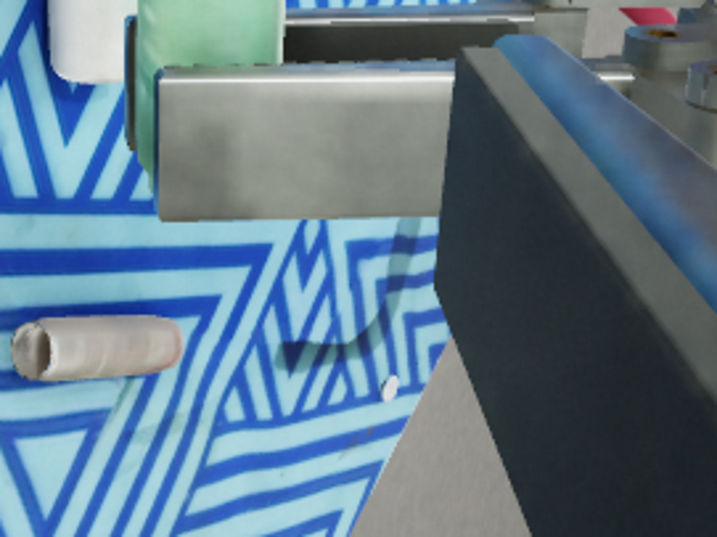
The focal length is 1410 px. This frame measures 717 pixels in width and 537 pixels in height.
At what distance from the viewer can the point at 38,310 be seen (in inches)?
16.19

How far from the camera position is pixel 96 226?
423 mm

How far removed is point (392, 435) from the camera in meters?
0.629

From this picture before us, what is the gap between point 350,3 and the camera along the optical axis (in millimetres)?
507

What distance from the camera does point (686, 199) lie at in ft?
0.247

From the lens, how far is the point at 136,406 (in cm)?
46.4

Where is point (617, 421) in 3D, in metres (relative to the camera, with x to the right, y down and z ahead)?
(0.012, 0.007, 0.067)

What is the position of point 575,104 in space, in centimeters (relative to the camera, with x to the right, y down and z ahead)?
(1.4, -1.0, 9.2)

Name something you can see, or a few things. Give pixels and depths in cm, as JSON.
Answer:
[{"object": "pinkish-beige thread spool", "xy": [62, 339], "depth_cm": 39.8}]

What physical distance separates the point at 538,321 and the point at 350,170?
0.400 feet

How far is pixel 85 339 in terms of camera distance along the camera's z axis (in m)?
0.406

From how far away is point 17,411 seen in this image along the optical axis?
0.415 m

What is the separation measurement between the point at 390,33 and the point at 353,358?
1.177ft

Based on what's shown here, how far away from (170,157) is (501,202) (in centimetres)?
11.0
